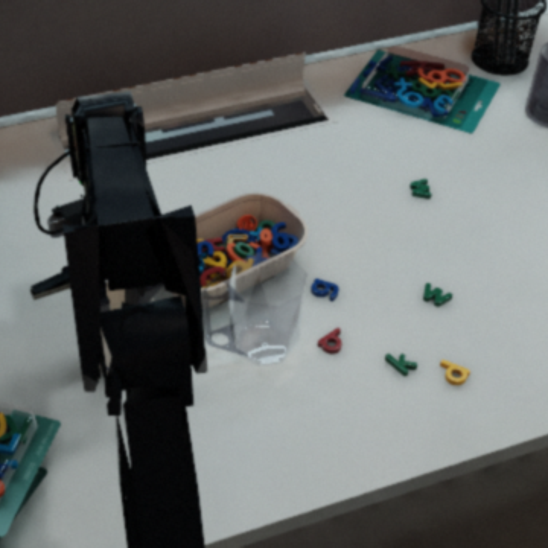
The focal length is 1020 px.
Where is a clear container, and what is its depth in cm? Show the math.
Pixel: (259, 300)
Edge pixels: (245, 359), (258, 251)
Size in pixels = √((258 − 245)² + (359 − 251)²) = 109 px
Physical size ≈ 11.5 cm
Distance = focal length × physical size / size in pixels = 1020 × 11.5 / 109 = 107.6 cm
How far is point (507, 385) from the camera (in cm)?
107.3
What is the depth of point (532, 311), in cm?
114.9
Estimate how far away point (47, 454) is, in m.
1.012
